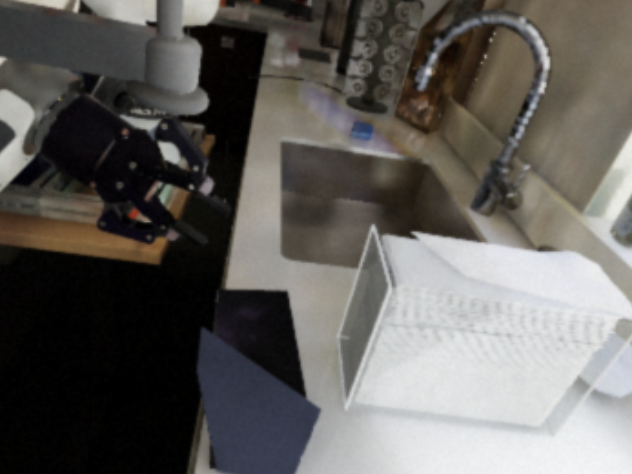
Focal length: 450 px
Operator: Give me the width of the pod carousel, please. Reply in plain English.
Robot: It's about 18.7 centimetres across.
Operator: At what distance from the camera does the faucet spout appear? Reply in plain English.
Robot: It's 81.9 centimetres away.
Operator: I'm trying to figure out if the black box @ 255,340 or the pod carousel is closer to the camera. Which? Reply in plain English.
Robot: The black box, I think.
